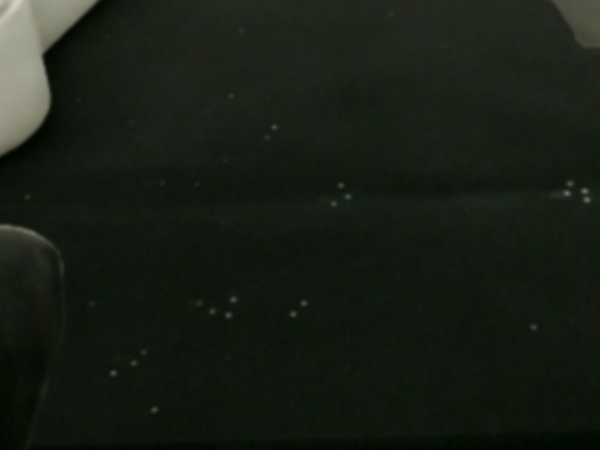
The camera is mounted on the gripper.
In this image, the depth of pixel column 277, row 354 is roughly 22.2cm.
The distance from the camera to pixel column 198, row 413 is 21.2cm.
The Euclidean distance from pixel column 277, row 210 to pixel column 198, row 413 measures 6.7cm.
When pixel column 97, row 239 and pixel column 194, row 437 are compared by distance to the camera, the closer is pixel column 194, row 437.
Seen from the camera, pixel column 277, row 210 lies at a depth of 26.0cm.
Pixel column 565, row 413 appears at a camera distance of 20.4cm.
